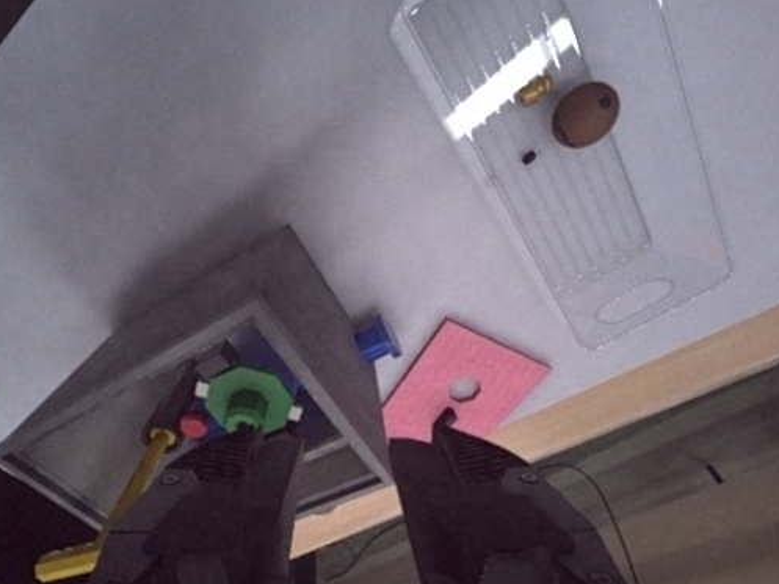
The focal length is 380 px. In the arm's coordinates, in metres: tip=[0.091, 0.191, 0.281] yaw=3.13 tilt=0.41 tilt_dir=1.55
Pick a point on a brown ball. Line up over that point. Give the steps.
Brown ball: pixel (580, 126)
Going straight down, the gripper lands at: (341, 278)
Gap right in the image ~ 0.146 m
Gap up in the image ~ 0.115 m
Image right, in the arm's axes = (cos(yaw), sin(yaw)) = (cos(3.13), sin(3.13)) = (-1.000, 0.012)
Image up, in the arm's axes = (-sin(yaw), cos(yaw)) = (-0.012, -1.000)
Move = gap right * image right + gap up * image up = 0.146 * (-1.000, 0.012) + 0.115 * (-0.012, -1.000) = (-0.147, -0.113) m
Goal = tip + move = (0.091, 0.191) + (-0.147, -0.113) = (-0.056, 0.078) m
Distance to move = sqrt((-0.147)**2 + (-0.113)**2) = 0.185 m
Lined up already (within 0.02 m)? 0.185 >= 0.02, so no
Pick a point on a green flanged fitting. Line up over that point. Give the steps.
Green flanged fitting: pixel (237, 401)
Going straight down, the gripper lands at: (341, 278)
Gap right in the image ~ -0.068 m
Gap up in the image ~ -0.039 m
Image right, in the arm's axes = (cos(yaw), sin(yaw)) = (cos(3.13), sin(3.13)) = (-1.000, 0.012)
Image up, in the arm's axes = (-sin(yaw), cos(yaw)) = (-0.012, -1.000)
Move = gap right * image right + gap up * image up = -0.068 * (-1.000, 0.012) + (-0.039) * (-0.012, -1.000) = (0.068, 0.038) m
Goal = tip + move = (0.091, 0.191) + (0.068, 0.038) = (0.159, 0.229) m
Distance to move = sqrt(0.068**2 + 0.038**2) = 0.078 m
Lined up already (within 0.02 m)? 0.078 >= 0.02, so no
